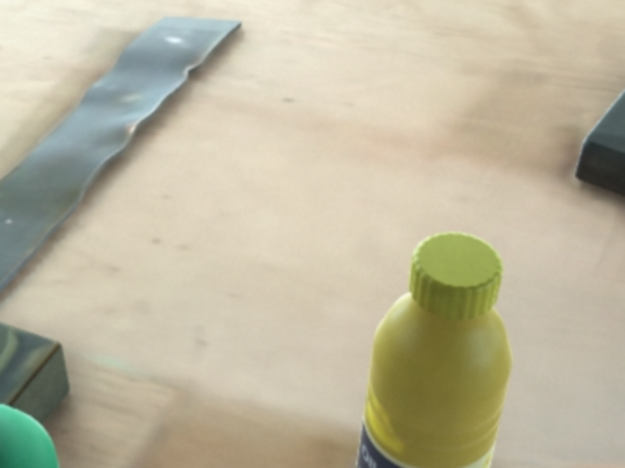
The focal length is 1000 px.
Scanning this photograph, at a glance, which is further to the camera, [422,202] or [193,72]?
[193,72]

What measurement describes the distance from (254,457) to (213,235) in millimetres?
128

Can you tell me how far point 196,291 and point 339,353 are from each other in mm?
72

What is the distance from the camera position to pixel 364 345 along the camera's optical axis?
42.5cm

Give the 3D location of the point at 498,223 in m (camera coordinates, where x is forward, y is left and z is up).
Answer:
(0.487, -0.088, 0.005)

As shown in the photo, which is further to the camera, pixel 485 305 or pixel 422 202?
pixel 422 202

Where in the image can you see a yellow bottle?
[423,447]

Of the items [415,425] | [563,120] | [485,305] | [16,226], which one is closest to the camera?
[485,305]

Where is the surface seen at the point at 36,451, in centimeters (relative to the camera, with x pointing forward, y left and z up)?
(27.3, 7.7, -6.1)

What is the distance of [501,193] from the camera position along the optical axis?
50.3 cm

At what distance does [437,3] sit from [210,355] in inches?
12.70

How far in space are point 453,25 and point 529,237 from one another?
194mm

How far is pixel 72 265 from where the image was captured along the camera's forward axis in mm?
456

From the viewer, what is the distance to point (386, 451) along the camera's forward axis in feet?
1.056

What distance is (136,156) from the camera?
518 millimetres

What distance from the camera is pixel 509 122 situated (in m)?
0.549

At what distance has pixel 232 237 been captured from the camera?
1.553 ft

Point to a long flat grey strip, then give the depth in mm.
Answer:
[8, 238], 462 mm

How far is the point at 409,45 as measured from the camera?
23.81 inches
